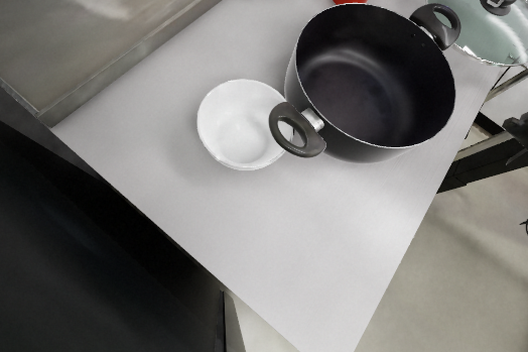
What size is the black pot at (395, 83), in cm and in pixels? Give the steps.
True size: about 25.6 cm
Edge pixels: (286, 75), (455, 87)
Size in pixels = sqrt((455 - 286)^2 + (87 - 75)^2) = 169 px
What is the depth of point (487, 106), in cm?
152.6
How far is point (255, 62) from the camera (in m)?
0.50
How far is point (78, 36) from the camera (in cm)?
45.3
